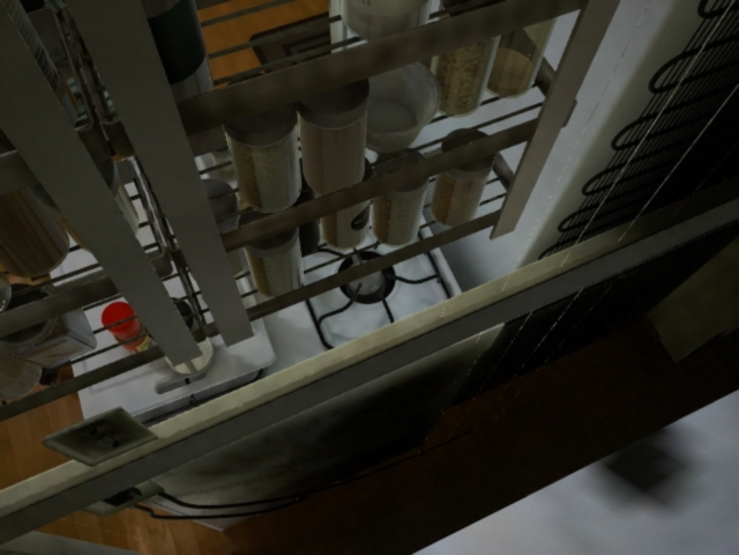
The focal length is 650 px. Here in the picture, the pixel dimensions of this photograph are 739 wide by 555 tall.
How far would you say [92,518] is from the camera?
1.78m

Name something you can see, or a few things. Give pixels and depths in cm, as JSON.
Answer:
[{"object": "jar", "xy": [335, 169], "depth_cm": 42.4}, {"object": "container", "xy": [68, 345], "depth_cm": 47.9}]

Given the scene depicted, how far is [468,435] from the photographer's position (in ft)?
6.29

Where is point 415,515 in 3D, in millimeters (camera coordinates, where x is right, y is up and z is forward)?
(127, -660, 1813)

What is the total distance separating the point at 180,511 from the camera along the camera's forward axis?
128.5cm

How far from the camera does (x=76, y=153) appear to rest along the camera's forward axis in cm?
30.4

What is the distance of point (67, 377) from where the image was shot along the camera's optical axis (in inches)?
76.86

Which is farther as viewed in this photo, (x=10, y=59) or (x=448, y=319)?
(x=448, y=319)

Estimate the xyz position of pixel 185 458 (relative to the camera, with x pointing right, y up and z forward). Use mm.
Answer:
(-219, -214, 774)

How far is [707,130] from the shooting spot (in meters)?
0.81

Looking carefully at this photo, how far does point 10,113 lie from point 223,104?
0.312 ft

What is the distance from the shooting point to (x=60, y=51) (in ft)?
4.45

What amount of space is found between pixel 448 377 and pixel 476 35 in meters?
0.88

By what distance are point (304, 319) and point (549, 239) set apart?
409 millimetres

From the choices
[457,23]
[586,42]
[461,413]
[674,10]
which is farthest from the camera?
[461,413]

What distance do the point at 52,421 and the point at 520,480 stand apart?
1.36m

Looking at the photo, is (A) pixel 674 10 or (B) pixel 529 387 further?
(B) pixel 529 387

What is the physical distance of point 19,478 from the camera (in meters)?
1.82
